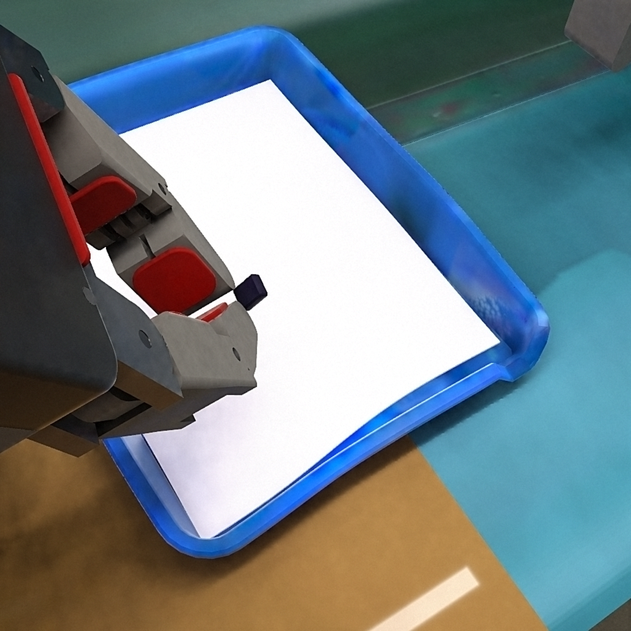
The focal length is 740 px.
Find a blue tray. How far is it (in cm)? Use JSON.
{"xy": [155, 90], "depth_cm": 50.4}
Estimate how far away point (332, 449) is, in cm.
39.0
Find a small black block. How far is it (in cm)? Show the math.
Position in the image: (252, 291)
Edges: (242, 281), (260, 302)
Span in pixels = √((260 − 242)² + (302 − 281)²) = 28 px
True span ≈ 1.2 cm
Distance = focal length × true span ÷ span in pixels = 740 × 1.2 ÷ 28 = 31.7 cm
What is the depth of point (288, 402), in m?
0.402
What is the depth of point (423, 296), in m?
0.451
